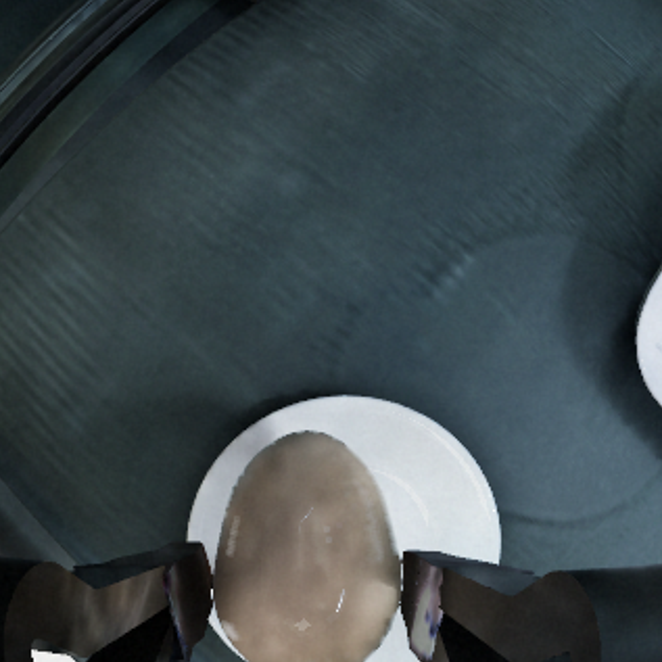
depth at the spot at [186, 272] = 17.5 cm
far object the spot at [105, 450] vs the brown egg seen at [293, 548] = the spot at [105, 450]
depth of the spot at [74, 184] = 17.8 cm
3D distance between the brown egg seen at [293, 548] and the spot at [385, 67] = 16.9 cm
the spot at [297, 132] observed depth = 18.2 cm
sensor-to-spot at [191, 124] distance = 18.2 cm
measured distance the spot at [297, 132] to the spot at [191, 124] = 3.9 cm
